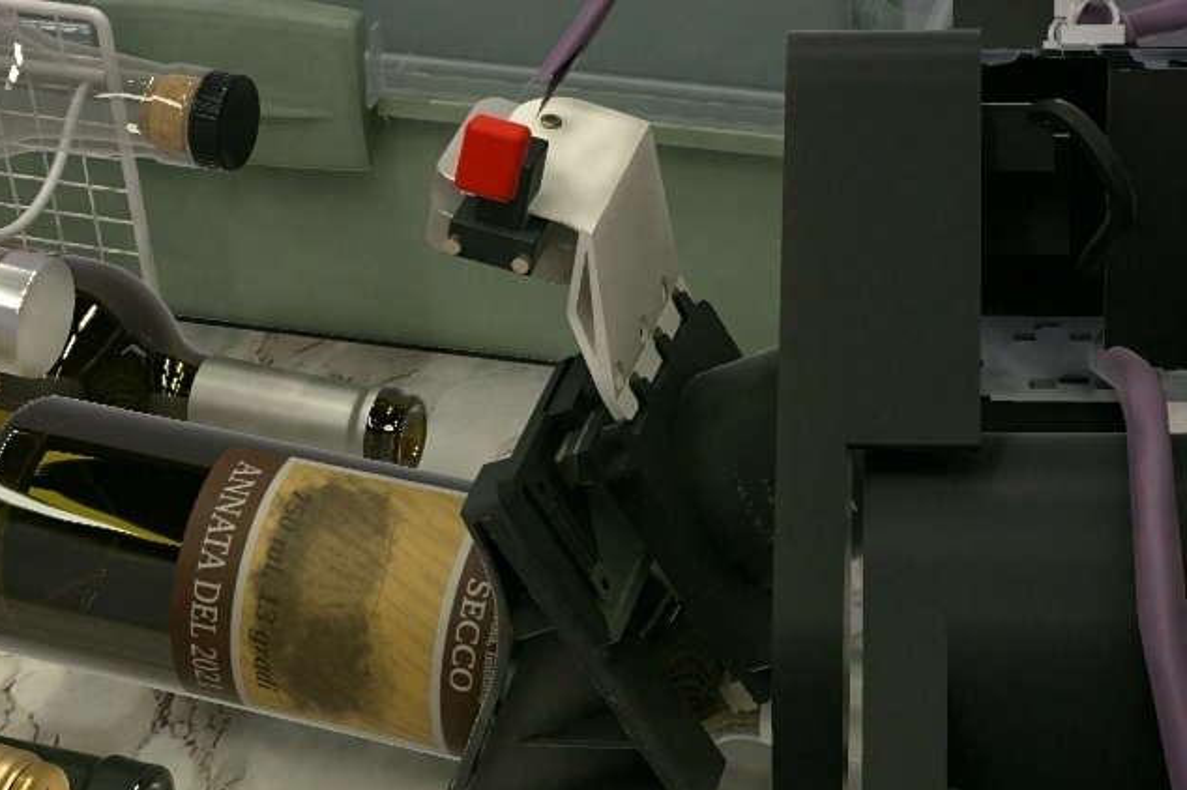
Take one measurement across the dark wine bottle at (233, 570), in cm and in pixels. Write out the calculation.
Physical size ≈ 7.3 cm
Edges: (202, 699), (265, 438)
Size in pixels = sqrt((265 - 202)^2 + (699 - 438)^2) = 268 px
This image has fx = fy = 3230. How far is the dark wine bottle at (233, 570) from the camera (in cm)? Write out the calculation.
Distance from the camera = focal length * physical size / size in pixels = 3230 * 7.3 / 268 = 88.0 cm
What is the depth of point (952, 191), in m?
0.474
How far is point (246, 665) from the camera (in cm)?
86.0
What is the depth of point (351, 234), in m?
1.055
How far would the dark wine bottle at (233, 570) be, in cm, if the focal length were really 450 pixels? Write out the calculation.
Distance from the camera = focal length * physical size / size in pixels = 450 * 7.3 / 268 = 12.3 cm
